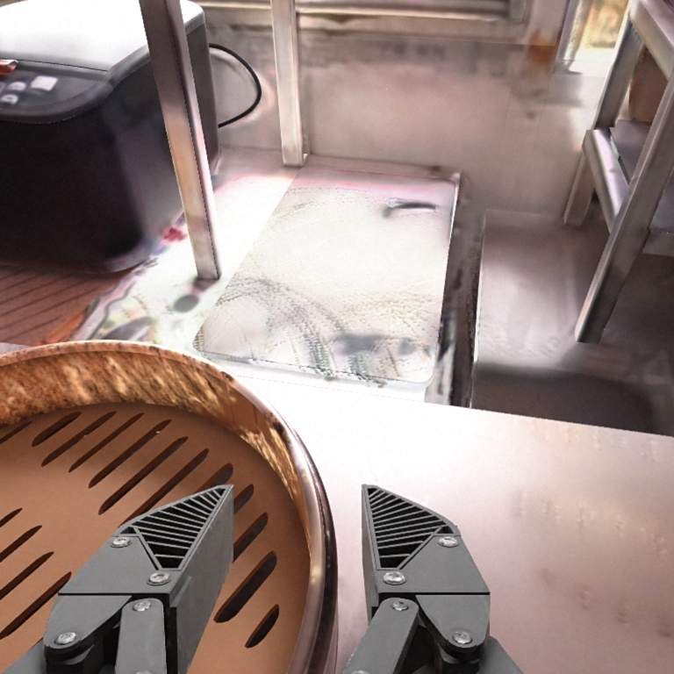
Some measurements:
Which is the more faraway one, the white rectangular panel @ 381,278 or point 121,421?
the white rectangular panel @ 381,278

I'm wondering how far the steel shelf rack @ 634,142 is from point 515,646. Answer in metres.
0.663 meters

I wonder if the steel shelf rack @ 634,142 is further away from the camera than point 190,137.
yes

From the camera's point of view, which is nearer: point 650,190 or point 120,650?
point 120,650

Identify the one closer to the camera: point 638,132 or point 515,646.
point 515,646

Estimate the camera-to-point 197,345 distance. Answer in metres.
0.537 meters

